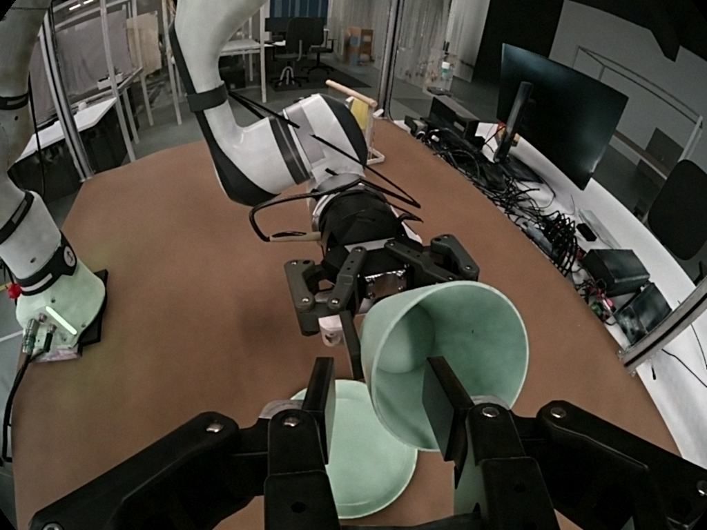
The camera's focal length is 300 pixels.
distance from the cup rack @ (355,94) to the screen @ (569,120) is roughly 67 cm
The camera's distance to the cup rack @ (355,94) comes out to 69 cm.
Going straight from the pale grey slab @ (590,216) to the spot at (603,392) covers 69 cm.
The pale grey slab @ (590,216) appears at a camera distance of 79 cm.
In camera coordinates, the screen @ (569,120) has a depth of 68 cm.
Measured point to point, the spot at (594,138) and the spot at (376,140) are 70 cm apart.
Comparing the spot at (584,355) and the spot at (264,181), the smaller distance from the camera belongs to the spot at (264,181).
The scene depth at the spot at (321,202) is 29 cm.
